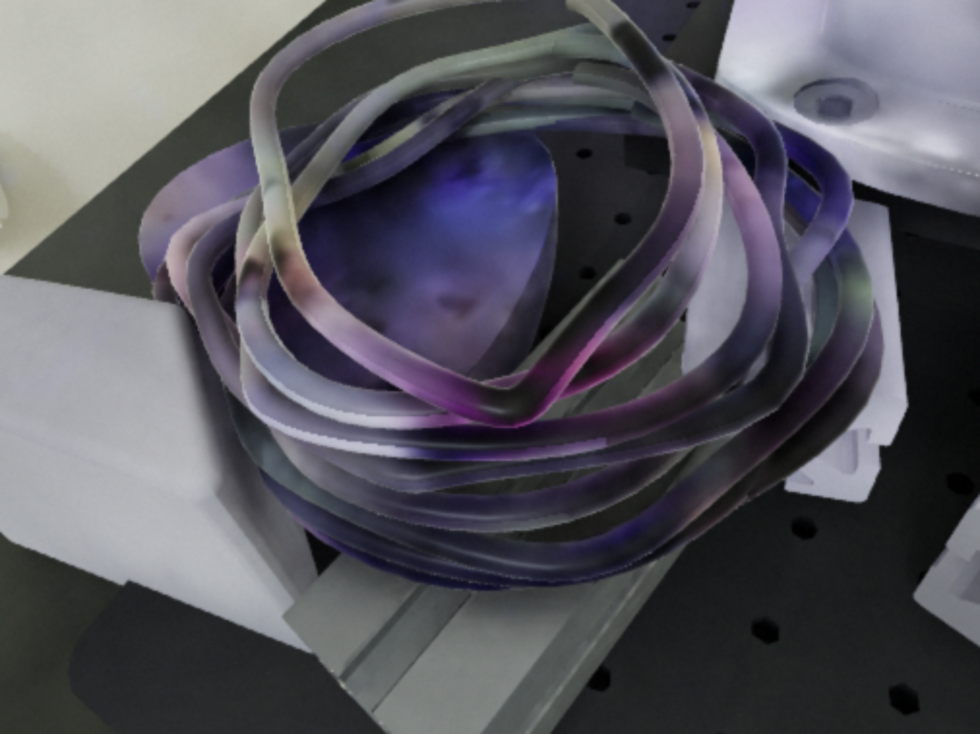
object width the coil: 120 mm.
